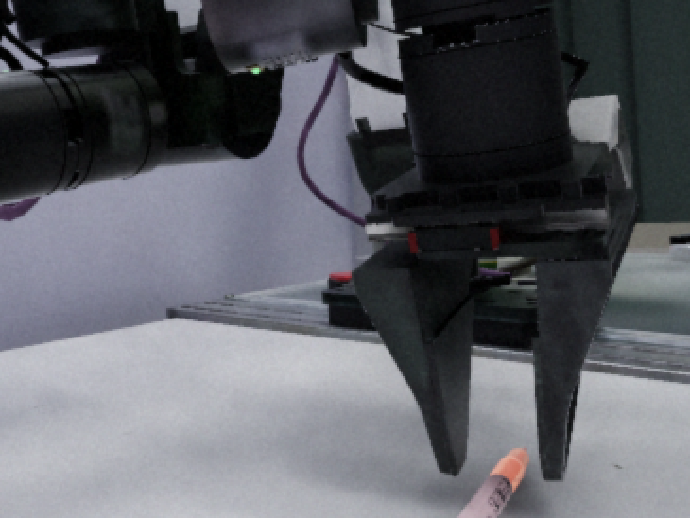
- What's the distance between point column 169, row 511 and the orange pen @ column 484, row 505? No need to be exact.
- Approx. 12 centimetres
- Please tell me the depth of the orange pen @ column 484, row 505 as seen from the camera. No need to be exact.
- Approx. 30 centimetres
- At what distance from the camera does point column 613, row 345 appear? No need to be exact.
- Approx. 59 centimetres
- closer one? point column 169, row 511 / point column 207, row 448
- Point column 169, row 511
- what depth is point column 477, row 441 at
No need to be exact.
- Approx. 40 centimetres
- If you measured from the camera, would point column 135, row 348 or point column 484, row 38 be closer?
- Point column 484, row 38
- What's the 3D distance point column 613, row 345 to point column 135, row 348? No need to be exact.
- Approx. 34 centimetres
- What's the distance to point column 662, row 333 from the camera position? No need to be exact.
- Approx. 61 centimetres
